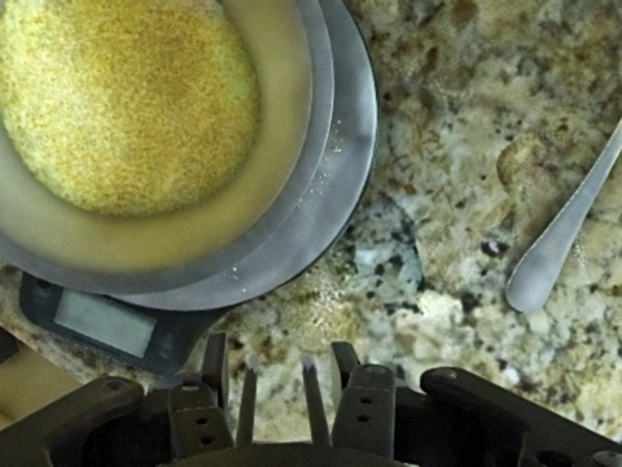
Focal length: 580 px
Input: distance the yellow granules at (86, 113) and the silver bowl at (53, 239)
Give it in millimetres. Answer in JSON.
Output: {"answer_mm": 48}
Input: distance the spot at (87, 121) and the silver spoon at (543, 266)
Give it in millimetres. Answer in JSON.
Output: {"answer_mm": 215}
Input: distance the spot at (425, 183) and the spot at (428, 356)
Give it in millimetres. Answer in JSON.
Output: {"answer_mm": 85}
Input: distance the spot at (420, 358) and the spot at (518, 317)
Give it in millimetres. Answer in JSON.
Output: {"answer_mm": 52}
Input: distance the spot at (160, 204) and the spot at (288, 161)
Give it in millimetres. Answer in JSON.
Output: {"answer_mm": 58}
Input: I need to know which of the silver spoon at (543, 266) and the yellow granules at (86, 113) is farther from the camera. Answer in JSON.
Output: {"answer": "silver spoon"}
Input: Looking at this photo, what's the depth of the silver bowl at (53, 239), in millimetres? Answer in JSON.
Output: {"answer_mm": 192}
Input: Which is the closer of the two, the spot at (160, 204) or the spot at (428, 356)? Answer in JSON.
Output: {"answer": "spot at (160, 204)"}
